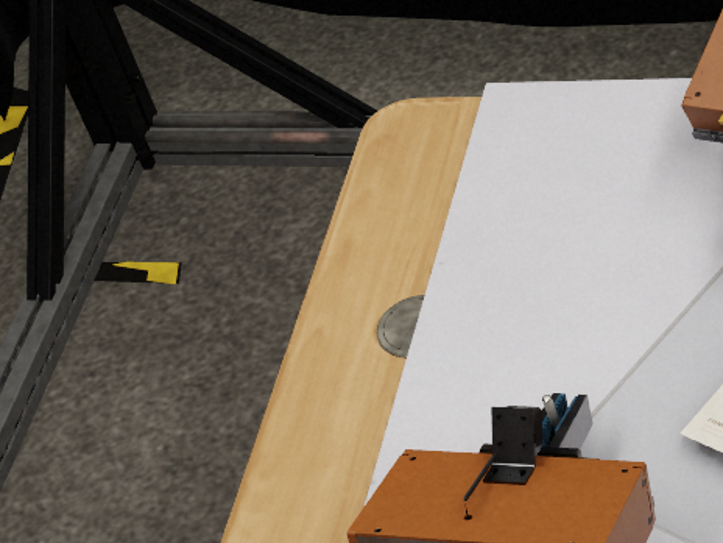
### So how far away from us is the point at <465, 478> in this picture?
3.6 ft

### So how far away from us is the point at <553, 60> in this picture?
8.5 ft

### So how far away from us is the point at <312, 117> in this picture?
8.4 ft

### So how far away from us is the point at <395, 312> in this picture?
4.4 ft

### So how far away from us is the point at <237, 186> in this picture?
8.4 ft

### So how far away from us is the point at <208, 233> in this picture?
8.3 ft

